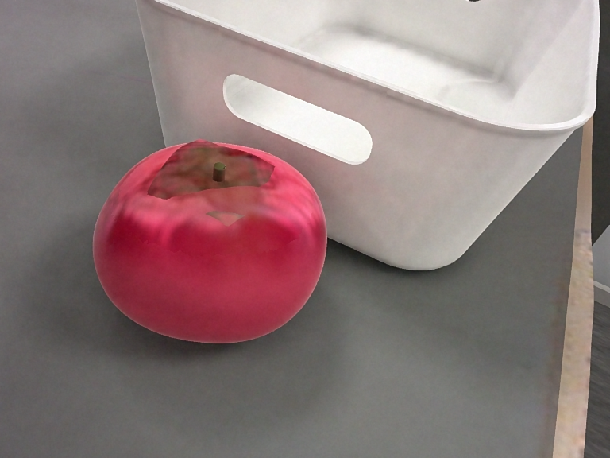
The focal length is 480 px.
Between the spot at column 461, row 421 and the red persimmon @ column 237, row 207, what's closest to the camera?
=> the red persimmon @ column 237, row 207
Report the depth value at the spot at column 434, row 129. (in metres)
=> 0.169 m
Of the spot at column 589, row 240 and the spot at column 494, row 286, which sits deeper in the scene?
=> the spot at column 589, row 240
